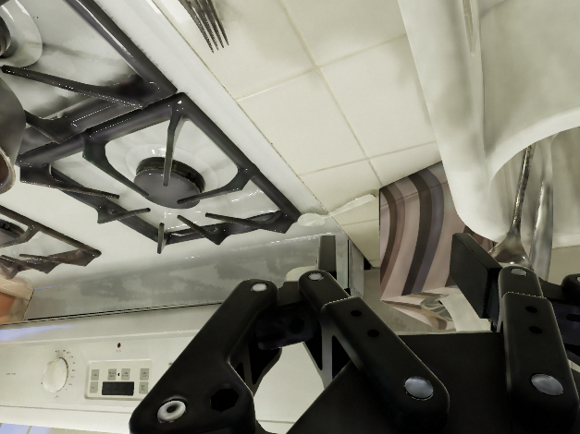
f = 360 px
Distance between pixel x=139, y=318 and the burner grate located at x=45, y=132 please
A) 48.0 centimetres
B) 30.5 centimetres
B
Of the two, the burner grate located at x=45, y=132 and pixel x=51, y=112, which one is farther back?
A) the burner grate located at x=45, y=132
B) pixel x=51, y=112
B
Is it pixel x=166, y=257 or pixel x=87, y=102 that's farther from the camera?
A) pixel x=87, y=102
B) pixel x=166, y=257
B
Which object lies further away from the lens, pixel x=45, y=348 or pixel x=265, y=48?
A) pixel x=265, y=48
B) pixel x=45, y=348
B
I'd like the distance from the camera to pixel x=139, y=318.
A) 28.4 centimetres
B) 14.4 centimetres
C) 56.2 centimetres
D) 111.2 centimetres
C
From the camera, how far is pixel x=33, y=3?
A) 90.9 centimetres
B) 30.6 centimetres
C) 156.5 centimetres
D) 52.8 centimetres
B
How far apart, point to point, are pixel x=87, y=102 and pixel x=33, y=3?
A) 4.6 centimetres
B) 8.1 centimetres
B
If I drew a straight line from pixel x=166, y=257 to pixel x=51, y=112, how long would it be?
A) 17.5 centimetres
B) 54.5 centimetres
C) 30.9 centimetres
C
